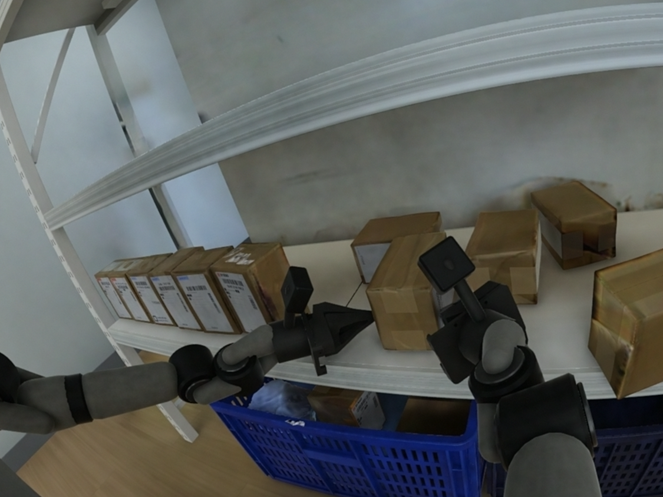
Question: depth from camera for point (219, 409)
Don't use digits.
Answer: seventy-four centimetres

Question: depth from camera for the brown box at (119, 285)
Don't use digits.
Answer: eighty-one centimetres

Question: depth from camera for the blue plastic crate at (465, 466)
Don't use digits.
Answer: fifty-two centimetres

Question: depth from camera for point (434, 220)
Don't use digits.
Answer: sixty-two centimetres

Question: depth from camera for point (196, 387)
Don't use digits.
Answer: forty-two centimetres

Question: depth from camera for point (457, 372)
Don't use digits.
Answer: thirty-six centimetres

